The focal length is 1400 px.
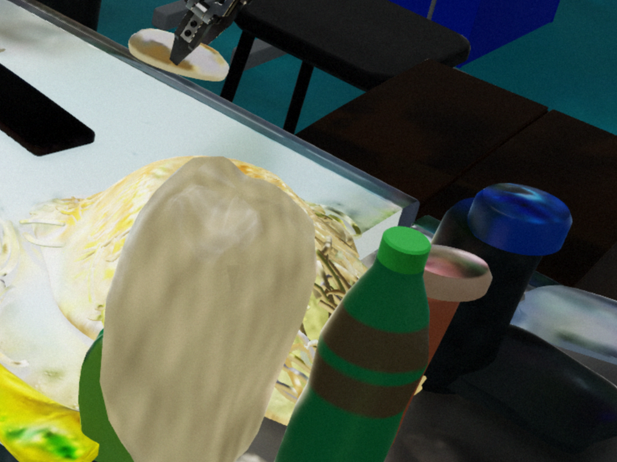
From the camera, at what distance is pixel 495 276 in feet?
3.318

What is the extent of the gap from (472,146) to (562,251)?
262 millimetres

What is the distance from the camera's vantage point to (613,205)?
69.64 inches

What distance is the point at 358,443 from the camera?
87.7 centimetres

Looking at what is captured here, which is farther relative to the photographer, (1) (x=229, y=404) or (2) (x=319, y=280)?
(2) (x=319, y=280)

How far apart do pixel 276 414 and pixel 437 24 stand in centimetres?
151.0

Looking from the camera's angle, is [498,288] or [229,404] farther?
[498,288]

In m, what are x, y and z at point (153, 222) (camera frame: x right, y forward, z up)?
(-0.088, 0.796, 0.005)

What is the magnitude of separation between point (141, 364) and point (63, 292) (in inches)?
10.01

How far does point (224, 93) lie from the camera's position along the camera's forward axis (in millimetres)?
2354

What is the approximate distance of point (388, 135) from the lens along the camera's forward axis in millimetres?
1860

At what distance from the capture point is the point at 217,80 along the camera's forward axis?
115.8cm

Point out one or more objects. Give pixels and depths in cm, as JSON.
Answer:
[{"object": "black phone", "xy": [27, 108], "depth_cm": 127.8}, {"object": "green drink bottle", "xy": [342, 407], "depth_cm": 86.6}]

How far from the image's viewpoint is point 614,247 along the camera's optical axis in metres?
1.697

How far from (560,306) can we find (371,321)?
366 millimetres

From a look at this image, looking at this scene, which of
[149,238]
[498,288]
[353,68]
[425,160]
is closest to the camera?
[149,238]

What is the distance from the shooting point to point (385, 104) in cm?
194.4

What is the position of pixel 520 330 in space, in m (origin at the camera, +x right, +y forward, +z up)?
(0.171, 1.127, -0.080)
